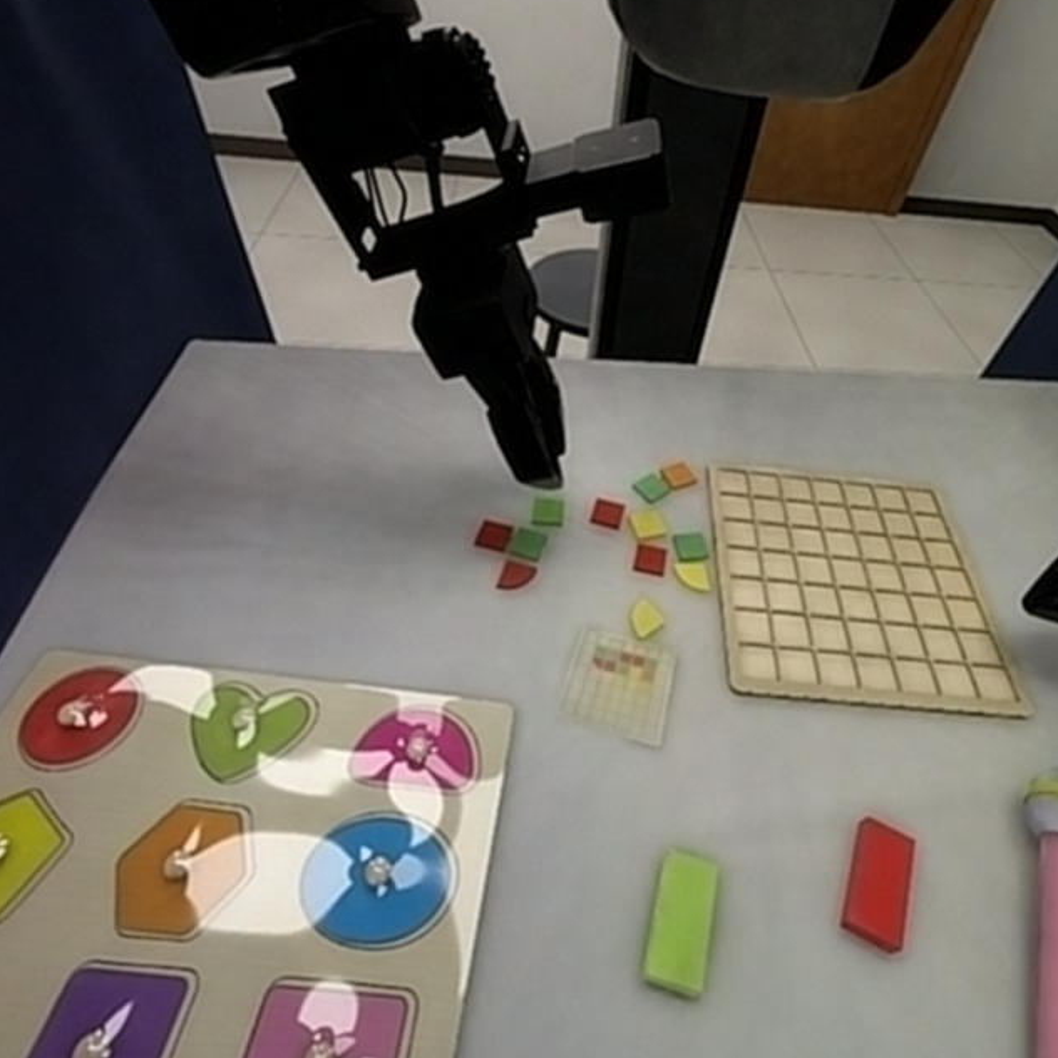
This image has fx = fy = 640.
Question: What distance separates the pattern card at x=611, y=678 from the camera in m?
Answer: about 0.433m

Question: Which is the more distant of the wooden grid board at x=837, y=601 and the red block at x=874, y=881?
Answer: the wooden grid board

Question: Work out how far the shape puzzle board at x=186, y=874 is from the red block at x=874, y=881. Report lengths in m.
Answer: about 0.364m

